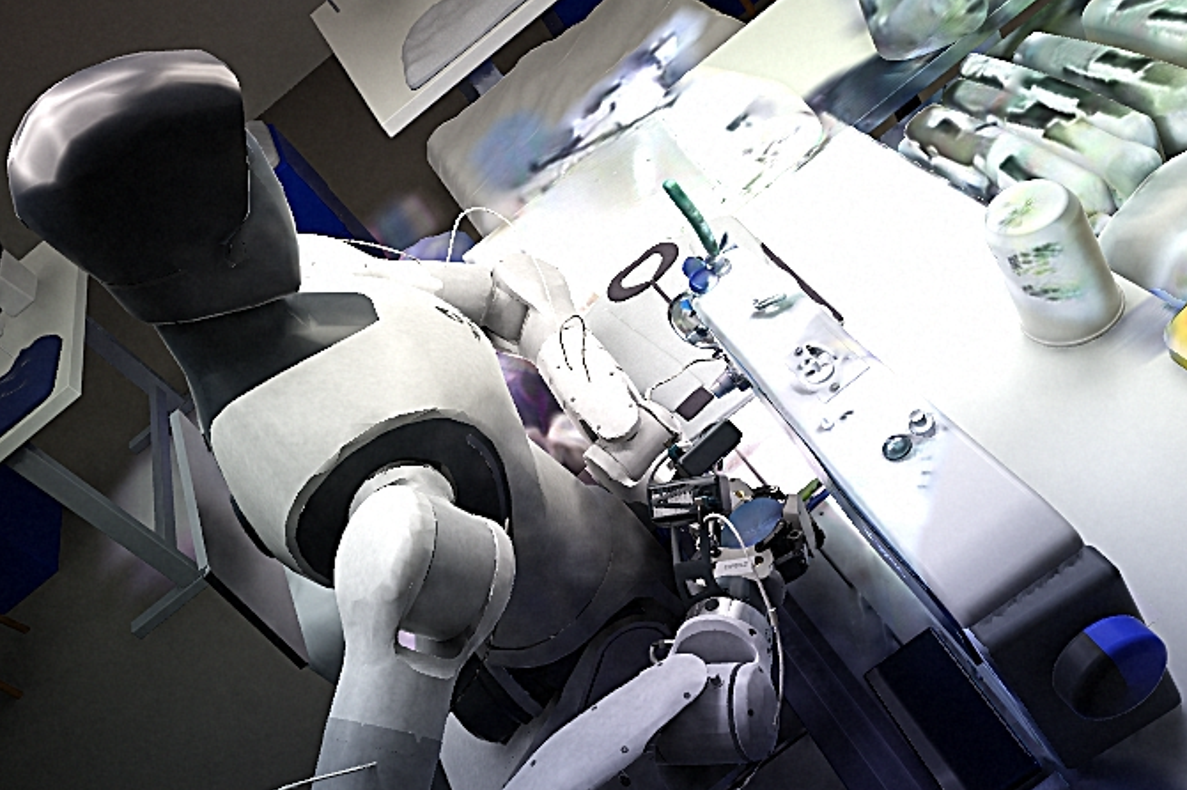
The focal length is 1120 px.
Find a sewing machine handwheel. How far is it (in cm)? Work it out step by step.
Position in the image: (1099, 681)
Edges: (1070, 708), (1149, 629)
Span in pixels = √((1149 - 1070)² + (708 - 629)²) = 112 px
True span ≈ 7.3 cm
Distance from the camera = focal length × true span / span in pixels = 1120 × 7.3 / 112 = 73.0 cm
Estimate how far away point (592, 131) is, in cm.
197.1
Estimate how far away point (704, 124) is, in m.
1.77
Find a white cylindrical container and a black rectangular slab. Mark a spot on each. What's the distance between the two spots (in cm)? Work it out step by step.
White cylindrical container: at (1049, 289), depth ≈ 107.7 cm
Black rectangular slab: at (930, 670), depth ≈ 98.0 cm
Gap in the image plane ≈ 37.4 cm
Depth gap = 107.7 - 98.0 = 9.7 cm
Distance = √(gap in the image plane² + depth gap²) = √(37.4² + 9.7²) = 38.6 cm
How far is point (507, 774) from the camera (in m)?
1.39
